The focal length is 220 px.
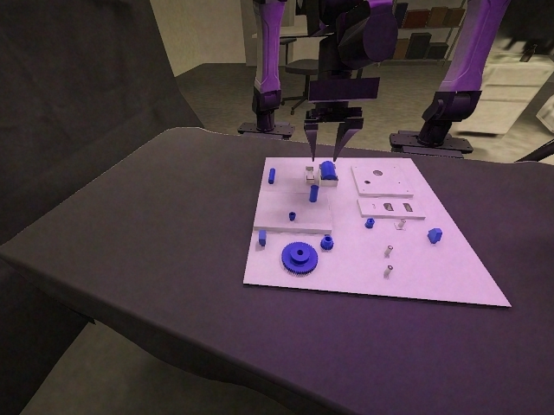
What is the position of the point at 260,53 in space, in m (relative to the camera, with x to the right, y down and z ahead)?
(-0.052, -0.414, 0.576)

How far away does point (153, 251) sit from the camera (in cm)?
40.1

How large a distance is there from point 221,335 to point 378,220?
35.3 cm

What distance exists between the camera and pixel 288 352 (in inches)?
11.16

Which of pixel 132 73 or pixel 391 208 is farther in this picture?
pixel 132 73

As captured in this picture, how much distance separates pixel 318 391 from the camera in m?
0.261

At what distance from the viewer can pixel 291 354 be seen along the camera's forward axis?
0.923 ft

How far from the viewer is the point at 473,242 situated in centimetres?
42.2

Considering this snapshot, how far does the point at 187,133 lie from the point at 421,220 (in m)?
0.754

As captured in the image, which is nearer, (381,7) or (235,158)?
(381,7)

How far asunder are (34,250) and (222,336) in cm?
44.4

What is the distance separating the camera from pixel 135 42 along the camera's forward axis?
119.3 cm

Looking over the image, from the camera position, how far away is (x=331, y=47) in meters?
0.349

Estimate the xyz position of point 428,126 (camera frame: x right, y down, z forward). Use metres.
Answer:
(0.405, -0.222, 0.635)

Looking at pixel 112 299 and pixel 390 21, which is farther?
pixel 112 299

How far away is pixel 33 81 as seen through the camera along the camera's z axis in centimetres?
77.2

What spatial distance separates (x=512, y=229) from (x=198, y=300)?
579mm
